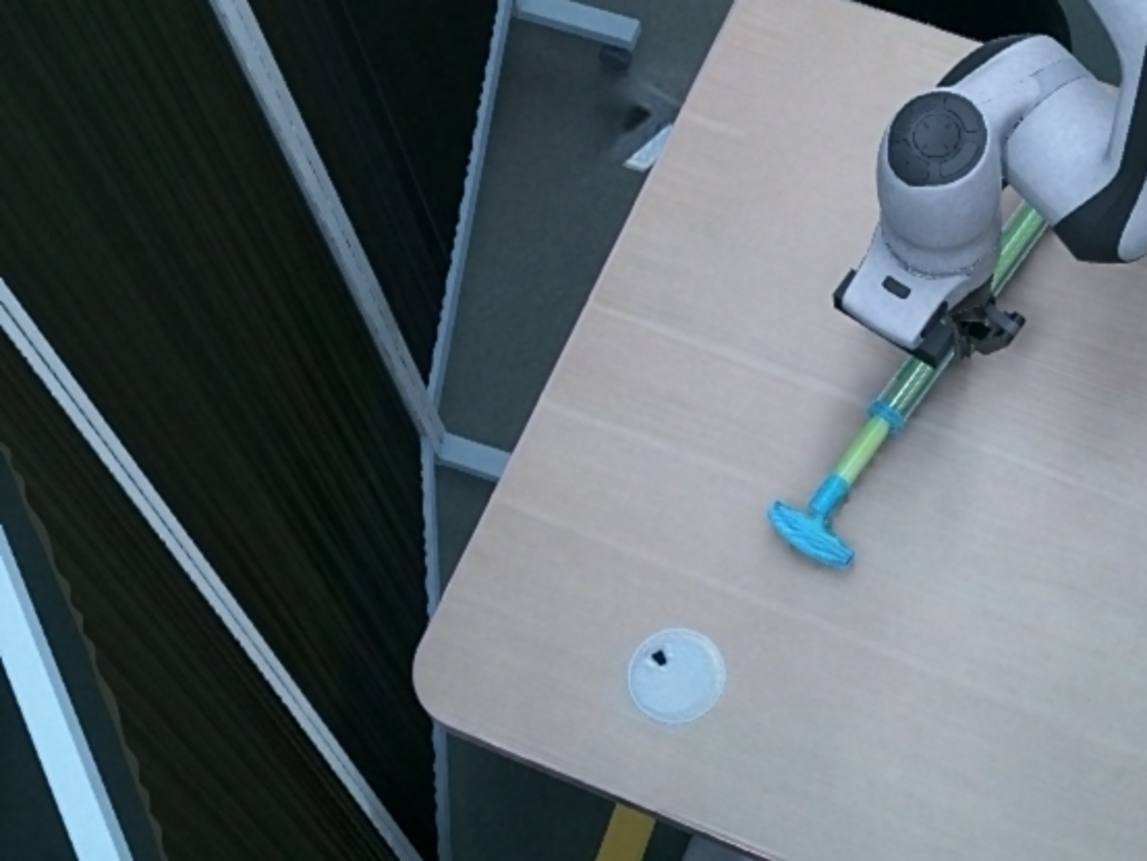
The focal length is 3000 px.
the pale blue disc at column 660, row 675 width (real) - 0.2 ft
